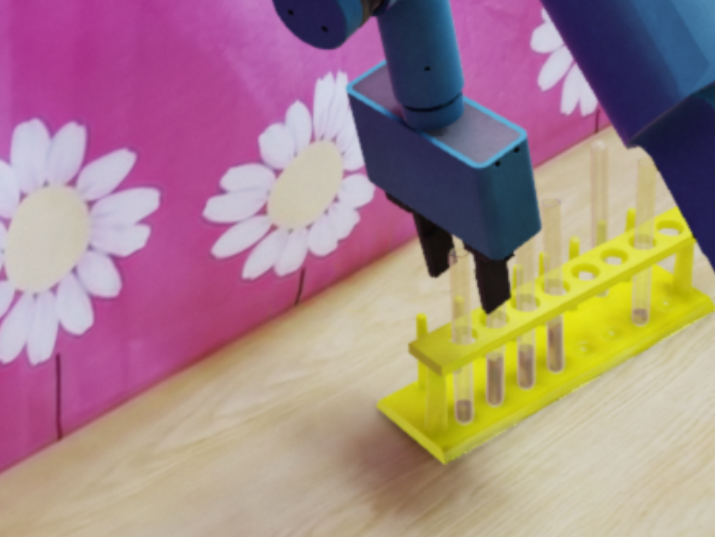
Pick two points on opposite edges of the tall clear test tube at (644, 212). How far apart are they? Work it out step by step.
Actual span ≈ 7.6 cm
Endpoints: (643, 249), (647, 157)
Apparent span = sqrt((647 - 643)^2 + (249 - 157)^2) = 92 px
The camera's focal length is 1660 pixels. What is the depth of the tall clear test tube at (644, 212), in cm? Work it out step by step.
Distance = focal length * actual span / apparent span = 1660 * 7.6 / 92 = 137.1 cm
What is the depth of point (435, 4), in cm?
103.7
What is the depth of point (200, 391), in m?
1.325
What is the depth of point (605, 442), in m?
1.272
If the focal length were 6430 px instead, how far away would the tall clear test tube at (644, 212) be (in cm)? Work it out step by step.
Distance = focal length * actual span / apparent span = 6430 * 7.6 / 92 = 531.2 cm
